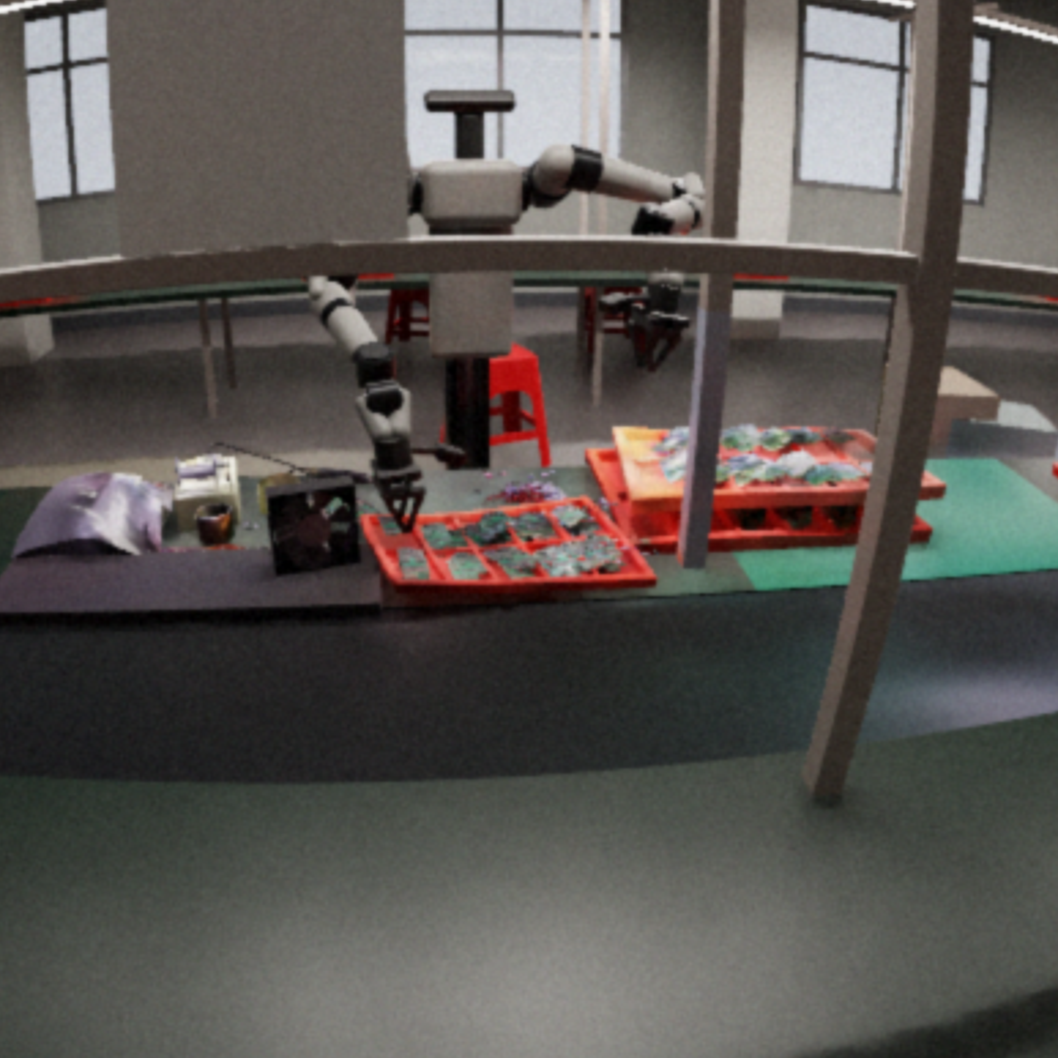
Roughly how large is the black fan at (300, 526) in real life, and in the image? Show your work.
Actual span: about 13.3 cm
Edge pixels: (267, 531), (358, 520)
Span in the image = sqrt((358 - 267)^2 + (531 - 520)^2) = 92 px
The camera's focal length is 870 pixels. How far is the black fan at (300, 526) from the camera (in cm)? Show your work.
Distance = focal length * actual span / span in the image = 870 * 13.3 / 92 = 125.8 cm
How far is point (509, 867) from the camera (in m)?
0.79
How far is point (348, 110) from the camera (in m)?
0.56
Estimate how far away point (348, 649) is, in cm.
113.5
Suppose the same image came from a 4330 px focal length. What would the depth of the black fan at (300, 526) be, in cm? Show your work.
Distance = focal length * actual span / span in the image = 4330 * 13.3 / 92 = 626.0 cm
